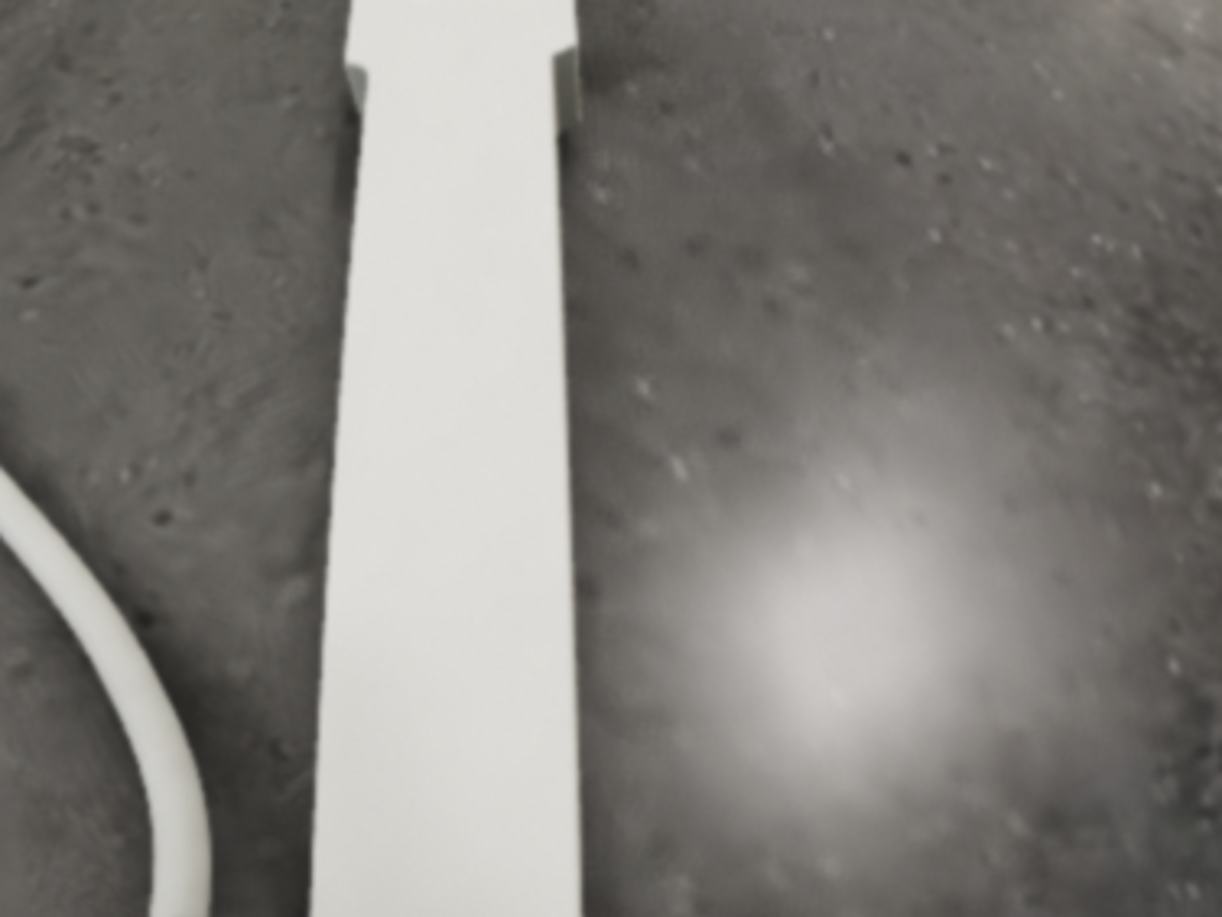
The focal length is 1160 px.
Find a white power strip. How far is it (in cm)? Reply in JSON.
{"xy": [466, 645], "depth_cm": 16.9}
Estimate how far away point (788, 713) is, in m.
0.185
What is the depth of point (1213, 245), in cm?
23.3
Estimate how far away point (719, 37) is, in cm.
28.5
